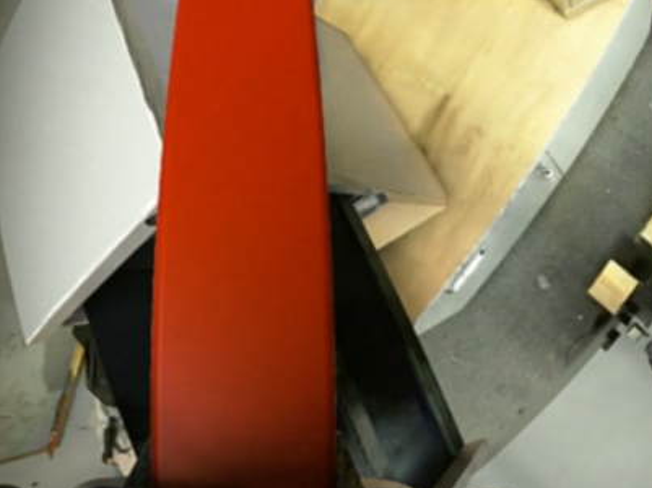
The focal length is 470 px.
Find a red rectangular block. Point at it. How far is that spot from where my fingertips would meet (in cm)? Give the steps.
Where the fingertips would meet: pixel (247, 461), depth ≈ 12.3 cm
Red rectangular block: pixel (228, 83), depth ≈ 11.4 cm
Ahead = object depth - fingertip depth = 11.4 - 12.3 = -0.9 cm
Right of the fingertips ≈ -0.5 cm
Down from the fingertips ≈ -10.2 cm
Total distance = sqrt(ahead^2 + right^2 + down^2) = sqrt((-0.9)^2 + (-0.5)^2 + (-10.2)^2) = 10.3 cm
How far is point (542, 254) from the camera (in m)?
1.481
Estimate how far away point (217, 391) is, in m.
0.094
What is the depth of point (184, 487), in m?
0.088
